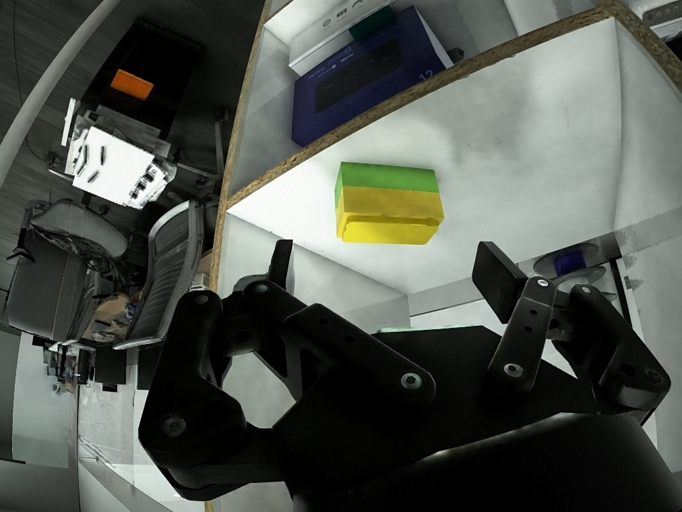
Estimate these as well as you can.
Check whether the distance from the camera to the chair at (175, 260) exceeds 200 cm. no
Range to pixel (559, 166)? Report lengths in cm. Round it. Maybe 22 cm.
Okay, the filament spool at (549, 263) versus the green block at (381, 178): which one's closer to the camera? Looks like the green block.
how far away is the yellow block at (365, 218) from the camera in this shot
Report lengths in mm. 205 mm, roughly.
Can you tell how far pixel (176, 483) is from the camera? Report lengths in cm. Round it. About 6 cm.
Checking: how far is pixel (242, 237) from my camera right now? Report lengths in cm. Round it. The depth is 27 cm.
